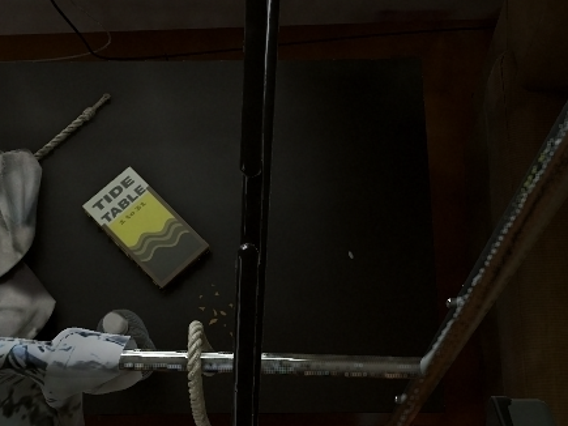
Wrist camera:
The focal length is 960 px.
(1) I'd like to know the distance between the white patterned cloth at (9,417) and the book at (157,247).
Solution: 38 centimetres
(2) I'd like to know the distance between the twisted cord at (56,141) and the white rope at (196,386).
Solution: 67 centimetres
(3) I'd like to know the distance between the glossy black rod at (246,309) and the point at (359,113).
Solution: 121 centimetres
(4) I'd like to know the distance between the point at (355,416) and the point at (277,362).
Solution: 46 centimetres
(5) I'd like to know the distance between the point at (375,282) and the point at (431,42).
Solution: 85 centimetres
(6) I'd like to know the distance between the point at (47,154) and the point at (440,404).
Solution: 69 centimetres
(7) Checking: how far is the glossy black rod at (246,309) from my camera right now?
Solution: 29 centimetres
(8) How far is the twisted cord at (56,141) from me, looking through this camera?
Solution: 146 centimetres
